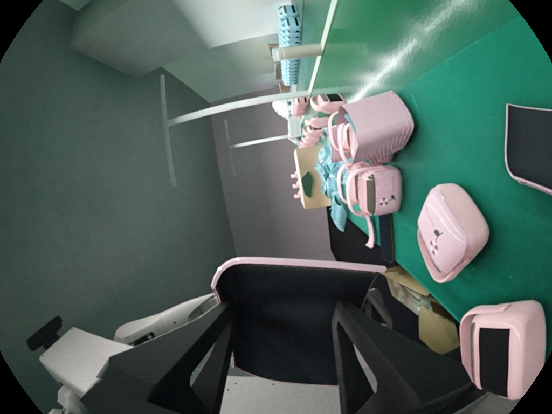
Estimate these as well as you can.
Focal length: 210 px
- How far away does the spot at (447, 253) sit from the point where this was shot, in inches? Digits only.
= 7.6
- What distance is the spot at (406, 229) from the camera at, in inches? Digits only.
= 16.5
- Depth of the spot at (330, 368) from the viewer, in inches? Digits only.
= 4.2
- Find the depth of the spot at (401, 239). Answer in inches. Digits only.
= 17.6
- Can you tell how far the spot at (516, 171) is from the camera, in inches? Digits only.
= 4.1
